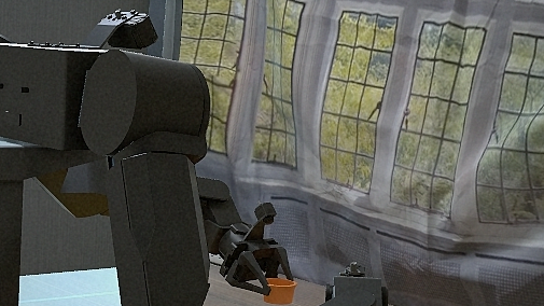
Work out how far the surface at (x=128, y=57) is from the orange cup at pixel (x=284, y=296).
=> It's about 0.80m.
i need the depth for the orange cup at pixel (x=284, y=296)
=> It's about 2.07m away.
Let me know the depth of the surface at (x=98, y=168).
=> 2.04m.
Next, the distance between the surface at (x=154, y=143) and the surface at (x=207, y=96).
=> About 0.09m apart.
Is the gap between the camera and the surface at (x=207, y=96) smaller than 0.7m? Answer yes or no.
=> no
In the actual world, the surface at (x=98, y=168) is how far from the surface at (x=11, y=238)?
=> About 0.55m, straight-line.
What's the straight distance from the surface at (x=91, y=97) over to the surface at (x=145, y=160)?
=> I'd say 0.13m.
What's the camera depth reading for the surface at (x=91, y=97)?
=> The camera is 1.43m from the surface at (x=91, y=97).
